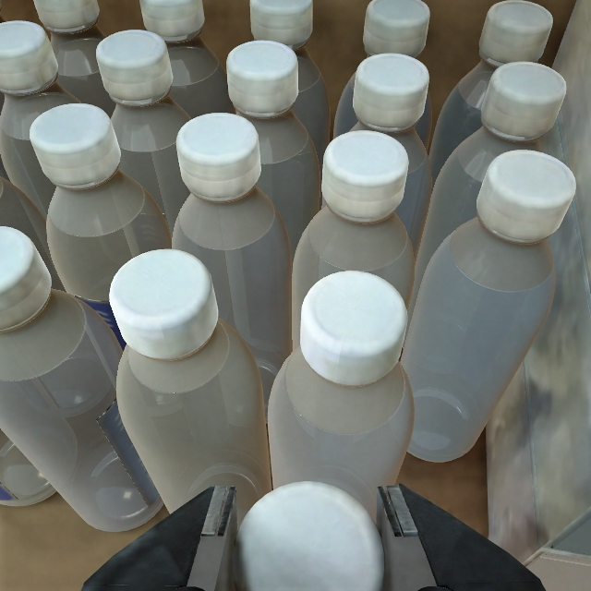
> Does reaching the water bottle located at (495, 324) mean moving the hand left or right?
right
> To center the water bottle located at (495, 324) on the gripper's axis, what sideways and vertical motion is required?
right: 79 millimetres, up: 31 millimetres
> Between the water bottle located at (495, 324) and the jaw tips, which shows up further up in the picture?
the water bottle located at (495, 324)
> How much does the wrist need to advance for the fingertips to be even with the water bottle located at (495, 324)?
110 millimetres
